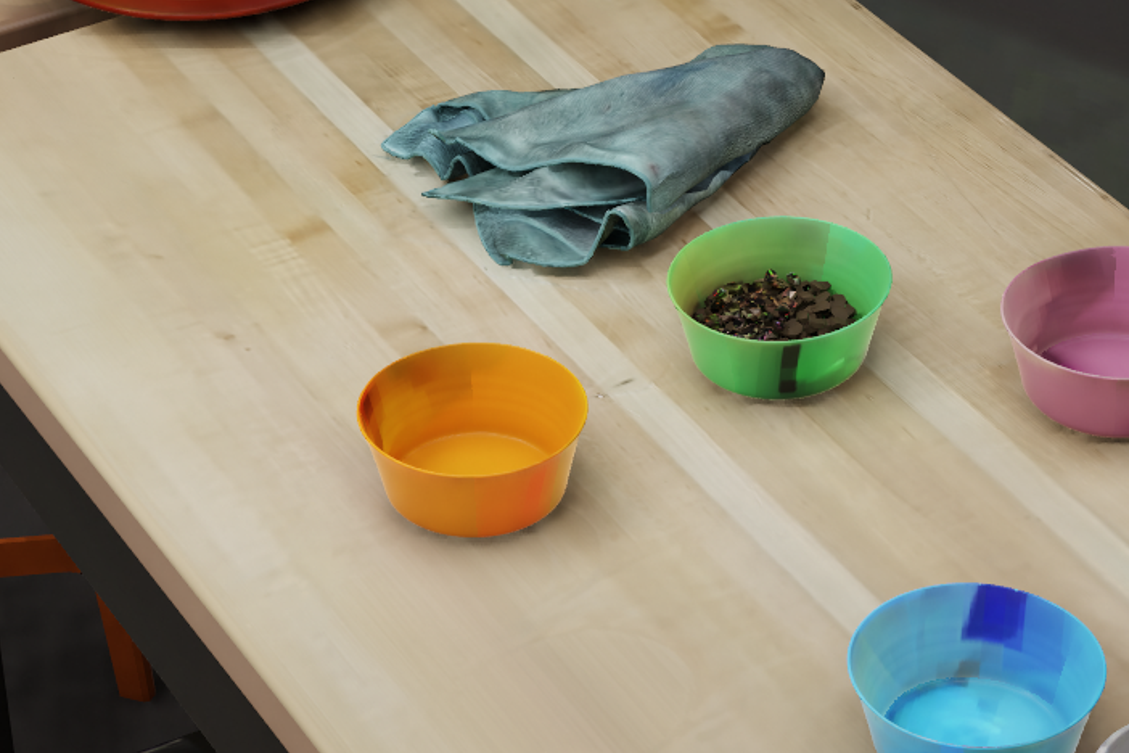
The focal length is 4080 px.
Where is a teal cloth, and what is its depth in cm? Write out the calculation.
Location: (520, 160)
Edges: (430, 197), (787, 128)
Size in pixels = sqrt((787 - 430)^2 + (197 - 128)^2) = 364 px
Real size: about 21.4 cm
Depth = focal length * real size / size in pixels = 4080 * 21.4 / 364 = 239.9 cm
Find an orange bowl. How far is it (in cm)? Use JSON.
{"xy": [452, 457], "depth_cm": 214.7}
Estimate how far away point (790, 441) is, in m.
2.14
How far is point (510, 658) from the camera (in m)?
2.01
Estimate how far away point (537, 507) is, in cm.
208.6
